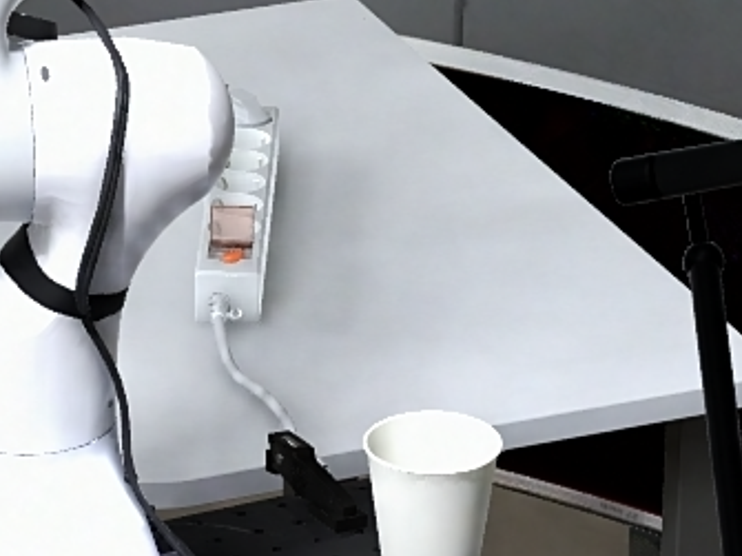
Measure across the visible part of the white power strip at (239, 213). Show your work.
Actual span ≈ 5.0 cm
Edge pixels: (204, 210), (269, 217)
Apparent span = sqrt((269 - 204)^2 + (217 - 210)^2) = 65 px
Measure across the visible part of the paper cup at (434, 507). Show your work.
Actual span ≈ 7.5 cm
Edge pixels: (374, 496), (486, 518)
Apparent span = sqrt((486 - 374)^2 + (518 - 496)^2) = 114 px
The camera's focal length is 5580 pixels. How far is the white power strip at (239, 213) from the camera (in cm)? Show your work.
Depth = focal length * actual span / apparent span = 5580 * 5.0 / 65 = 429.2 cm
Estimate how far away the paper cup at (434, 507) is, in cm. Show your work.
Depth = focal length * actual span / apparent span = 5580 * 7.5 / 114 = 367.1 cm
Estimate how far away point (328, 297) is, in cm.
416.4
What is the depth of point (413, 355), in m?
4.073
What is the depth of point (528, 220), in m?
4.299
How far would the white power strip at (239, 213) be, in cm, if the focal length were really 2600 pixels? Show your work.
Depth = focal length * actual span / apparent span = 2600 * 5.0 / 65 = 200.0 cm
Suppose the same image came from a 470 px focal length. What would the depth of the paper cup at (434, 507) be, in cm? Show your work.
Depth = focal length * actual span / apparent span = 470 * 7.5 / 114 = 30.9 cm
